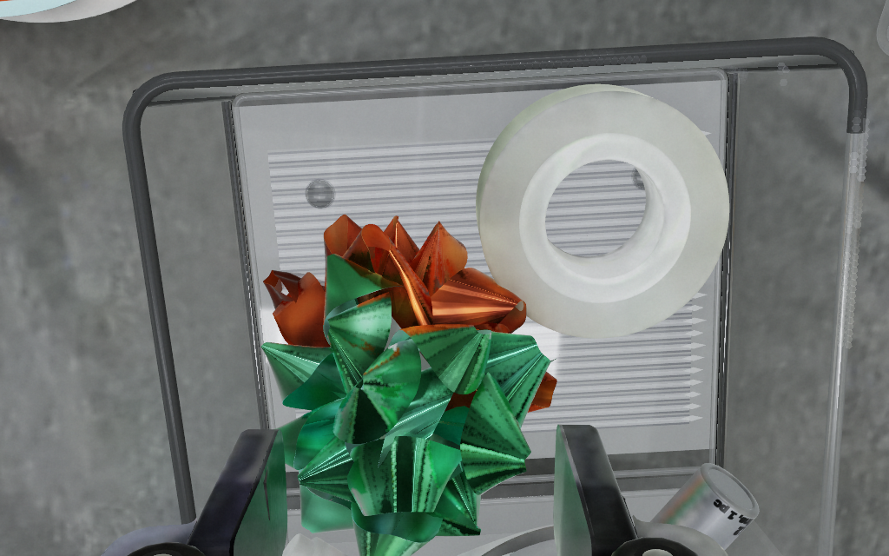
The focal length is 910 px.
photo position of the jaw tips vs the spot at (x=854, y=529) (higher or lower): higher
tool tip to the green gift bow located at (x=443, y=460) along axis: 0.6 inches
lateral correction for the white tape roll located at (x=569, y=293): right
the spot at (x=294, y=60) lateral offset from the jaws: left: 1.2 inches
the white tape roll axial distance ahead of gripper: 1.8 inches
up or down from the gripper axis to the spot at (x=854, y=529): down
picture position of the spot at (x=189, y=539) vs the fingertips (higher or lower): lower
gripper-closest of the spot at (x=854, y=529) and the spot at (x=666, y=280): the spot at (x=666, y=280)
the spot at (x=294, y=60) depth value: 8.1 inches
